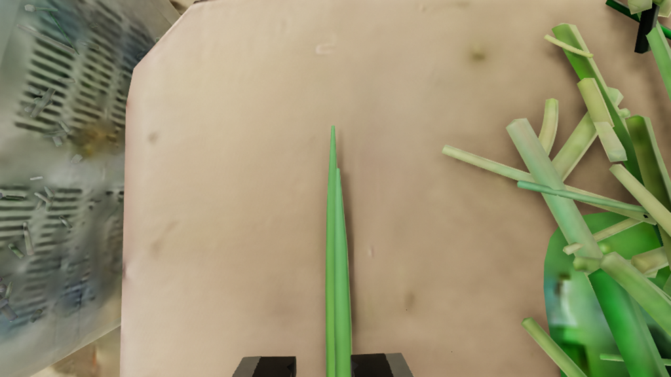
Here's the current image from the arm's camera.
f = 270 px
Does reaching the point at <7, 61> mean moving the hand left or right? left
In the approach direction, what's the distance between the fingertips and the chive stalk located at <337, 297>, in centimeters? 1.7 cm
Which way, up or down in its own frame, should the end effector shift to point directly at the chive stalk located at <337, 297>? up
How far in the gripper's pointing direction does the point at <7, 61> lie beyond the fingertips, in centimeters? 17.6 cm
